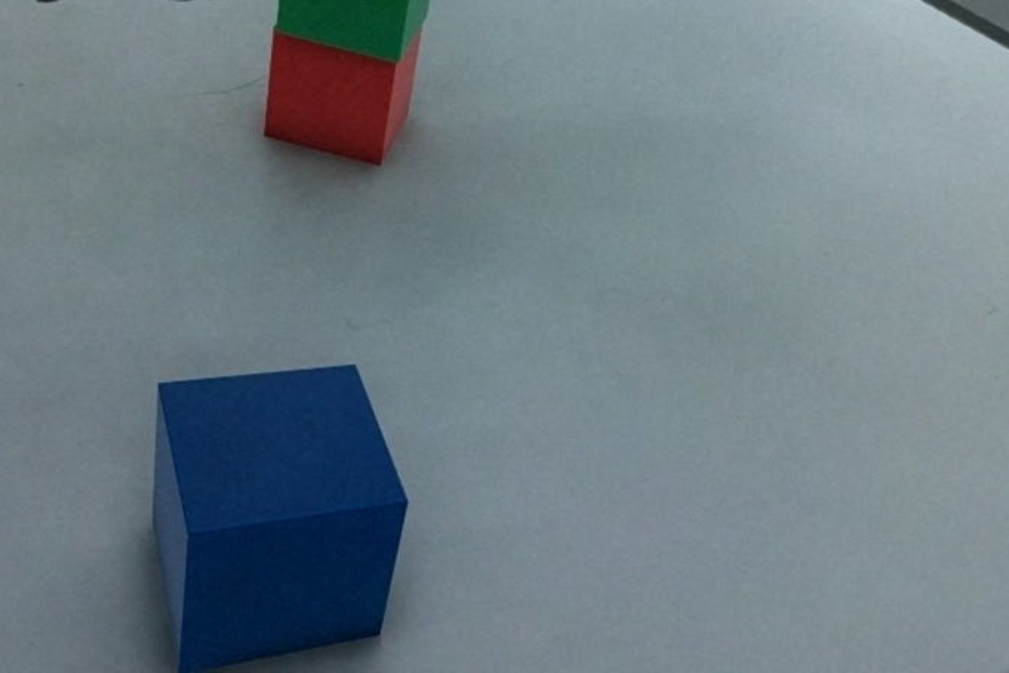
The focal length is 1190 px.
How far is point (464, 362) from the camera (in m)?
0.40
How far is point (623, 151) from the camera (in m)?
0.55
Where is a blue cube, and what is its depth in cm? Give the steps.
Location: (286, 461)
Edges: (256, 373), (304, 650)
Apparent size = sqrt((304 - 256)^2 + (650 - 373)^2) = 281 px
True size ≈ 7.0 cm
Distance from the camera = focal length * true size / apparent size = 1190 * 7.0 / 281 = 29.6 cm
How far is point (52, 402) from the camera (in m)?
0.35
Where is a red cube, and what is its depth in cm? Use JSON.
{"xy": [357, 113], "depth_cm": 48.3}
